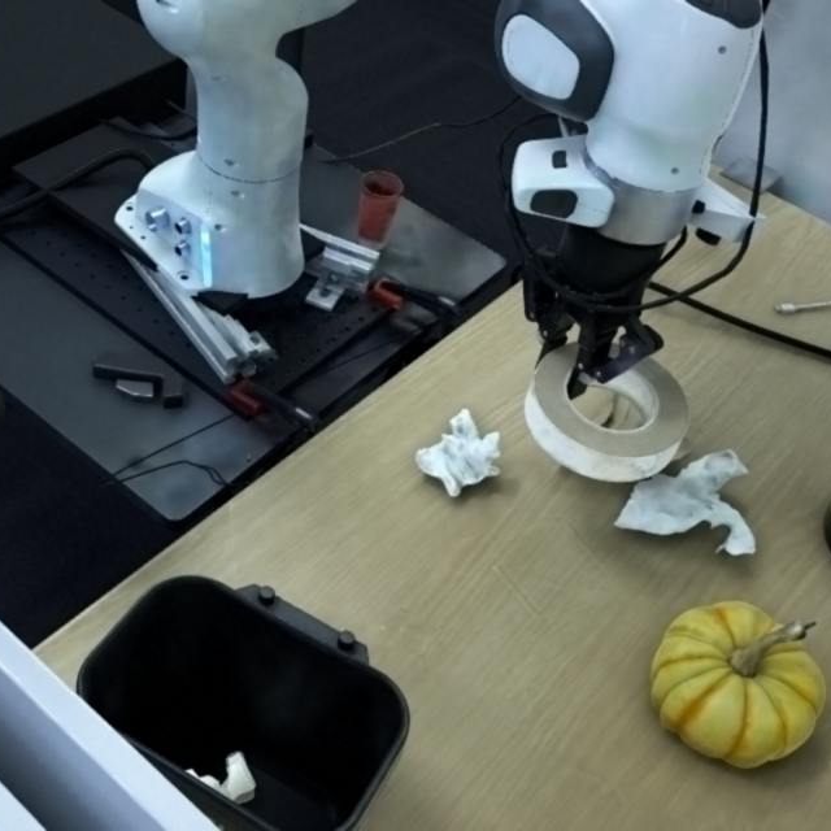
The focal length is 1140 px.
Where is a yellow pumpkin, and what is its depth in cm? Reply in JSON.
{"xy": [747, 671], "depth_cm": 86.0}
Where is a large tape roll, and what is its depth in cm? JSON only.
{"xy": [586, 442], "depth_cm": 88.1}
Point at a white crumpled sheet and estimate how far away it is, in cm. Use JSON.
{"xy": [700, 482], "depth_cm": 103.3}
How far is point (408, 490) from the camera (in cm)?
103.1
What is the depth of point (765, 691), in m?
0.851
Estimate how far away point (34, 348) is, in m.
1.226
